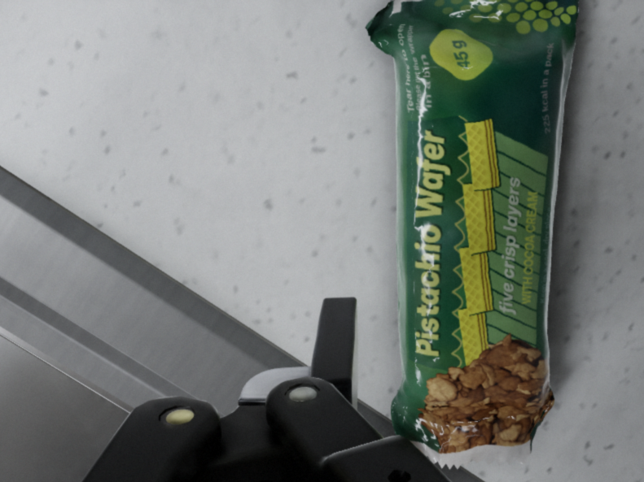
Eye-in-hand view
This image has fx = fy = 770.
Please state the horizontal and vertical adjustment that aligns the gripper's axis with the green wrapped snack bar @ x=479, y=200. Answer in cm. Left: 0.3 cm, up: 2.0 cm.
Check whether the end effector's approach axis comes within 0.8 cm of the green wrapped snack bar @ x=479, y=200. No.
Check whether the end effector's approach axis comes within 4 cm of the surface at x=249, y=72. No.
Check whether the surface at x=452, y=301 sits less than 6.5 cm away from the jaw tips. Yes.
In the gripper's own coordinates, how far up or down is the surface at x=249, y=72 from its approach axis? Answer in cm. Up: 4.8 cm.
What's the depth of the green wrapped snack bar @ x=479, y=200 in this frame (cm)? Approx. 19.3 cm.
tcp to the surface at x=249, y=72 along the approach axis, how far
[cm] Approx. 5.8 cm.
